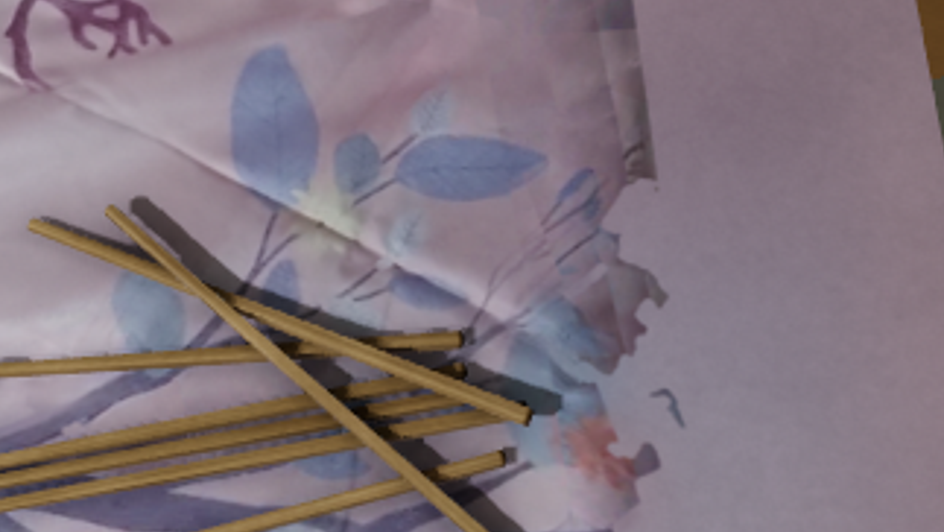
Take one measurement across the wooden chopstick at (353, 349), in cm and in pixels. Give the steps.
Real size ≈ 12.7 cm
Endpoints: (219, 297), (531, 418)
Size in the image = sqrt((531 - 219)^2 + (418 - 297)^2) = 335 px
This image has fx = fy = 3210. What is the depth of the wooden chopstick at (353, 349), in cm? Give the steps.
Depth = focal length * real size / size in the image = 3210 * 12.7 / 335 = 121.7 cm
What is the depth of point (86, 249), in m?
1.249
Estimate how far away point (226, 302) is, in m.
1.234
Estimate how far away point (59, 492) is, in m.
1.203
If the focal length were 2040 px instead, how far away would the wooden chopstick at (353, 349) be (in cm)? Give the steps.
Depth = focal length * real size / size in the image = 2040 * 12.7 / 335 = 77.3 cm
